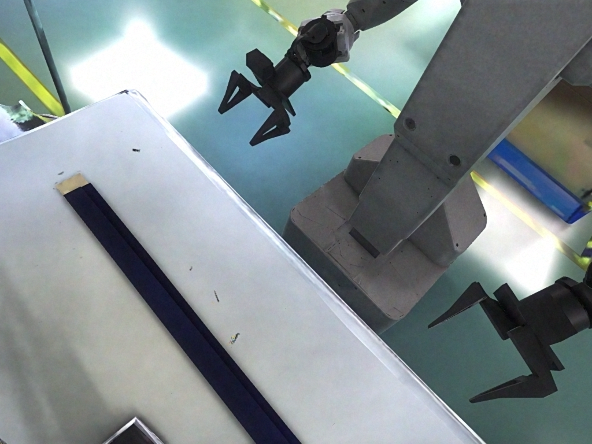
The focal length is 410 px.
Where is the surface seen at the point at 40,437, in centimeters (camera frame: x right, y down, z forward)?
(-28.5, 24.1, 45.7)

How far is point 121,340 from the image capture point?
52.5 centimetres

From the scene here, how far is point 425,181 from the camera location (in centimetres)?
99.4

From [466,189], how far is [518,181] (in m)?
0.889

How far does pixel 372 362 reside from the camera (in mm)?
578

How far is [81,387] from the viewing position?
1.608 ft

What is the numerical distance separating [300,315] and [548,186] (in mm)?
1802

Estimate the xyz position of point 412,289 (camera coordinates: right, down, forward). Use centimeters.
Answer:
(37.3, 21.7, 131.1)

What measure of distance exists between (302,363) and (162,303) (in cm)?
20.6

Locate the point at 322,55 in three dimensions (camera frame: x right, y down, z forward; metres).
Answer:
(0.047, -0.299, 0.735)

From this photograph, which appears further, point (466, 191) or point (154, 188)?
point (466, 191)

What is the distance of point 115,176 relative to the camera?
0.645 m

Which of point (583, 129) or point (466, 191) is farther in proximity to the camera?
point (583, 129)

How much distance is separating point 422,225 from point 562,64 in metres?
0.753

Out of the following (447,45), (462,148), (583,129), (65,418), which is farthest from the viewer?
(583,129)

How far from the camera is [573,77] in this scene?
673mm

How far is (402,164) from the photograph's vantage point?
3.335ft

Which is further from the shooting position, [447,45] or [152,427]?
[447,45]

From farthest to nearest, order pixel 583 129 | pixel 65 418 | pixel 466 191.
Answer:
pixel 583 129 → pixel 466 191 → pixel 65 418

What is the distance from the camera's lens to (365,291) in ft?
4.175

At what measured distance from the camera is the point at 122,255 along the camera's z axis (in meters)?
0.576

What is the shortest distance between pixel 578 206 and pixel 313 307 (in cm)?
180.0

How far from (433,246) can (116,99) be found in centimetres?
102.5
